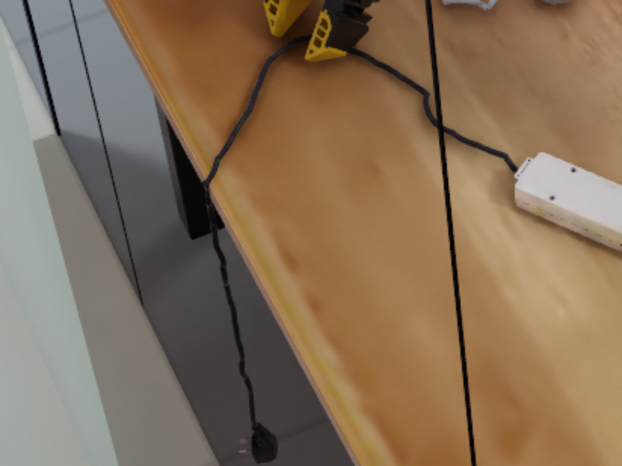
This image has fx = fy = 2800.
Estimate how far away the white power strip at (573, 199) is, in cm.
280.0
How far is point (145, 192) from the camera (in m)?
3.834
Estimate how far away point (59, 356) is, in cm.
337.5
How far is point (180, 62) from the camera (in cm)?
297.2
